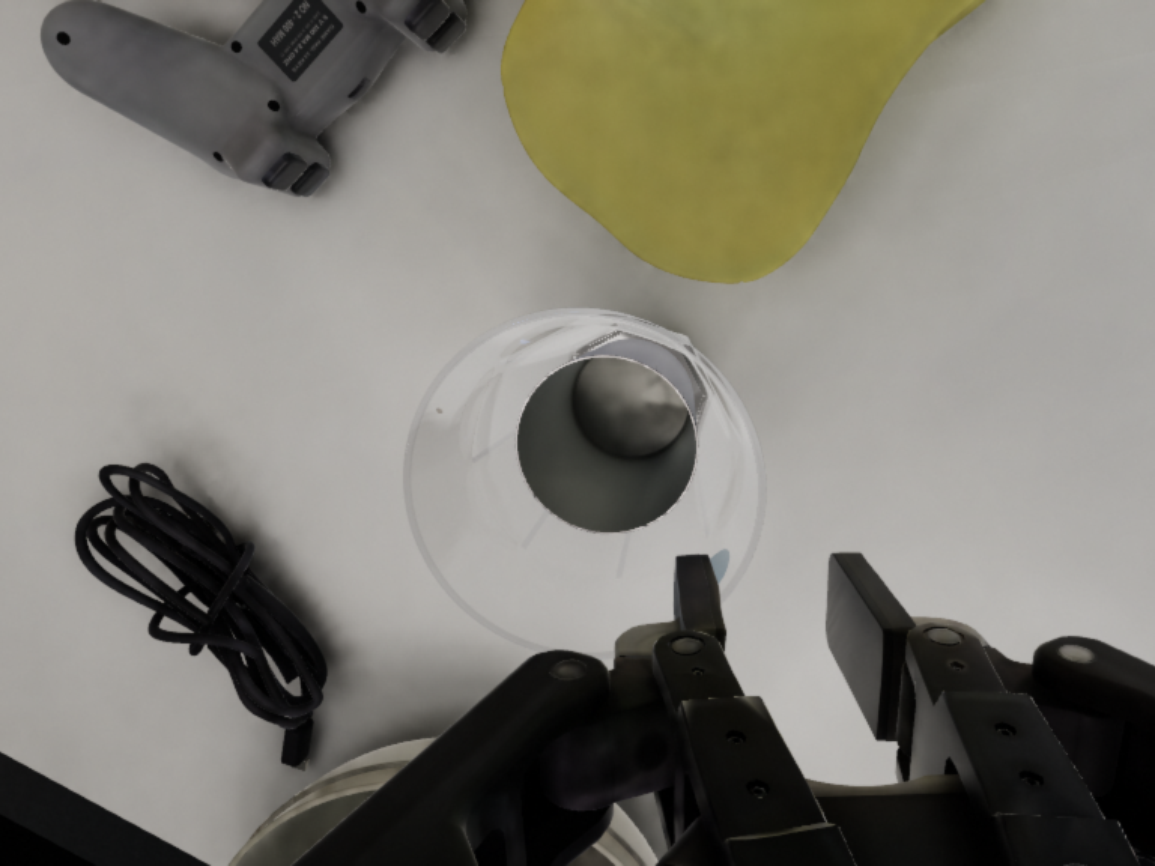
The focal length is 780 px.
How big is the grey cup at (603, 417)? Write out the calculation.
Real span ~ 6.2 cm
Edges: (597, 347), (615, 533)
Span in pixels = sqrt((615 - 597)**2 + (533 - 347)**2) = 187 px
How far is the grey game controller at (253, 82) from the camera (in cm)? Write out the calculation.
Real span ~ 6.4 cm
Edges: (253, 12), (253, 184)
Span in pixels = 184 - 12 = 172 px
Distance = focal length * real span / span in pixels = 780 * 6.4 / 172 = 29.0 cm
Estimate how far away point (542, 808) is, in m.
0.121
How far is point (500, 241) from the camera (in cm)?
33.4
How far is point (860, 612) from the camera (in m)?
0.146
